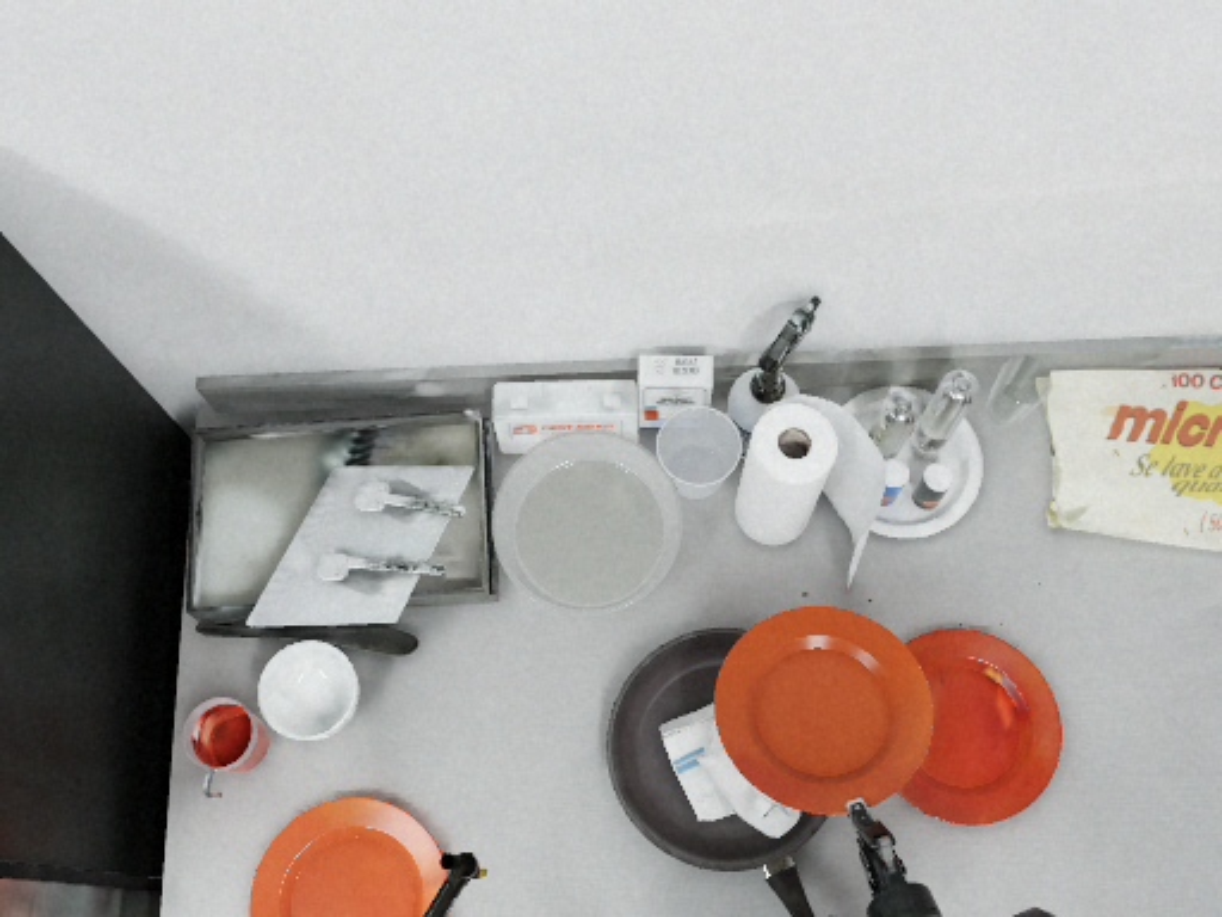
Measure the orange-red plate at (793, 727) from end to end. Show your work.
Physical size ≈ 26.0 cm
Opposite edges: (714, 710), (933, 710)
Apparent size = 933 − 714 = 219 px
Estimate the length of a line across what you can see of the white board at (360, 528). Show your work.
Physical size ≈ 21.6 cm
Opposite edges: (360, 466), (360, 623)
Apparent size = 623 − 466 = 157 px
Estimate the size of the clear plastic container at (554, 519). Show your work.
Physical size ≈ 26.2 cm
Opposite edges: (491, 522), (682, 522)
Apparent size = 682 − 491 = 191 px
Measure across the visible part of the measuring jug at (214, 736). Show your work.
Physical size ≈ 10.5 cm
Opposite edges: (192, 711), (244, 771)
Apparent size = √((244 − 192)² + (771 − 711)²) = 79 px
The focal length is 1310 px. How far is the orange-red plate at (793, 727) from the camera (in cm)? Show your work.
Depth = focal length × physical size ÷ apparent size = 1310 × 26.0 ÷ 219 = 155.5 cm
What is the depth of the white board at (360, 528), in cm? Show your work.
Depth = focal length × physical size ÷ apparent size = 1310 × 21.6 ÷ 157 = 180.2 cm
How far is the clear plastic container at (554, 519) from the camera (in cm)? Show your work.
Depth = focal length × physical size ÷ apparent size = 1310 × 26.2 ÷ 191 = 179.7 cm
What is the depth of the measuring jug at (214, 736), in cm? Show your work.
Depth = focal length × physical size ÷ apparent size = 1310 × 10.5 ÷ 79 = 174.1 cm
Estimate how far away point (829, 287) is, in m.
1.666
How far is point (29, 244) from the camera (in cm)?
148.8
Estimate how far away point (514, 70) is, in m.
1.216
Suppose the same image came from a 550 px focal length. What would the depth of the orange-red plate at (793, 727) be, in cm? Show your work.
Depth = focal length × physical size ÷ apparent size = 550 × 26.0 ÷ 219 = 65.3 cm
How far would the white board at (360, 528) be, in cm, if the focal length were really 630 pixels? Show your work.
Depth = focal length × physical size ÷ apparent size = 630 × 21.6 ÷ 157 = 86.7 cm
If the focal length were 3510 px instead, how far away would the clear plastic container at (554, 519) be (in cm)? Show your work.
Depth = focal length × physical size ÷ apparent size = 3510 × 26.2 ÷ 191 = 481.5 cm
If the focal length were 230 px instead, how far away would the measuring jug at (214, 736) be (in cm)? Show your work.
Depth = focal length × physical size ÷ apparent size = 230 × 10.5 ÷ 79 = 30.6 cm
